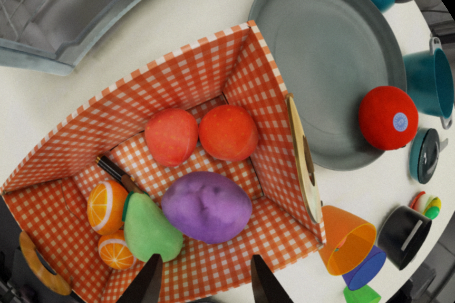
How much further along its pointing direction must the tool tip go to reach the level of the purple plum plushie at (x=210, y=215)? About 0.04m.
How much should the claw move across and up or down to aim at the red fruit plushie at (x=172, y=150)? Correction is 0.03m left and 0.03m up.
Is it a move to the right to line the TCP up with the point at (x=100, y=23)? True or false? False.
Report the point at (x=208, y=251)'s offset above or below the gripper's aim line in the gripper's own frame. The gripper should go 0.07m down.
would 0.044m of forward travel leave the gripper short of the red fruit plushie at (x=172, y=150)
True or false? True.
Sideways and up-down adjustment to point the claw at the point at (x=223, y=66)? 0.01m right and 0.10m up, then it's aligned.
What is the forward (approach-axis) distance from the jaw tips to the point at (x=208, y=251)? Roughly 0.05m.
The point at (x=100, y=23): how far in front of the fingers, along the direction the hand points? It's 0.11m.
